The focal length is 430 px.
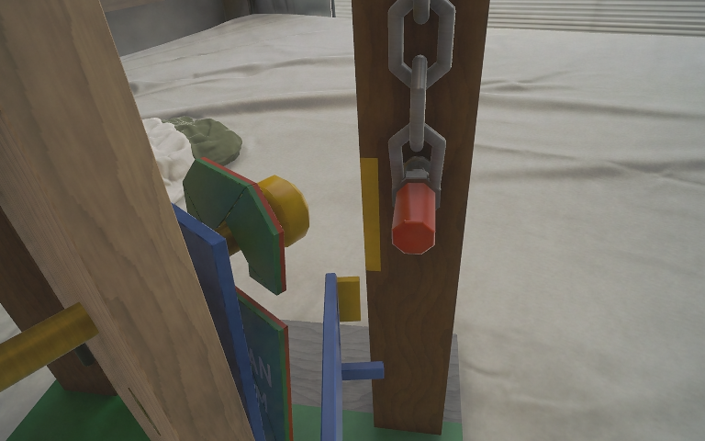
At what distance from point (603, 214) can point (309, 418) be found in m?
0.32

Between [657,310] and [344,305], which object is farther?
[657,310]

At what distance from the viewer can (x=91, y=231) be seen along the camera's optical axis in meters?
0.06

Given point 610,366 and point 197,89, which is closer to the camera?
point 610,366

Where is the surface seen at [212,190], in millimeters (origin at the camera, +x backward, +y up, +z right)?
(-133, 9, -43)

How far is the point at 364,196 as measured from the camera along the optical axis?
149mm

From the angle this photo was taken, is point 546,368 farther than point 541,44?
No

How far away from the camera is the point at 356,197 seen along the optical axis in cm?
44.7

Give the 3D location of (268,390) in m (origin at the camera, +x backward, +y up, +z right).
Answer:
(-0.155, -0.061, -0.030)

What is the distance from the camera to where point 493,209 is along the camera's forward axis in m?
0.41

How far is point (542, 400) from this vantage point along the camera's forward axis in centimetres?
25.0

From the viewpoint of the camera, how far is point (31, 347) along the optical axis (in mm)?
101

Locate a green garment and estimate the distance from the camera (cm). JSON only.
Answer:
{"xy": [217, 145], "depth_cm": 52.6}

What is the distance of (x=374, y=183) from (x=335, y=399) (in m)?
0.08

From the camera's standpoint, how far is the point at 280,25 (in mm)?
1219

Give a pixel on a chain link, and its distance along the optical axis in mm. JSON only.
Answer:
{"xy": [444, 9], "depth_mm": 95}

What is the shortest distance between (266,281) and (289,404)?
0.05 metres

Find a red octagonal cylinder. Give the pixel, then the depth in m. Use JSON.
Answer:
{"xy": [419, 220], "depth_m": 0.107}

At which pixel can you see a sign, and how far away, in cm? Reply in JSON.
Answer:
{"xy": [208, 182], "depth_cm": 13.3}

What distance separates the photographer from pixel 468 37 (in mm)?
115

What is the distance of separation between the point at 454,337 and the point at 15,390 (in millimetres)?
295
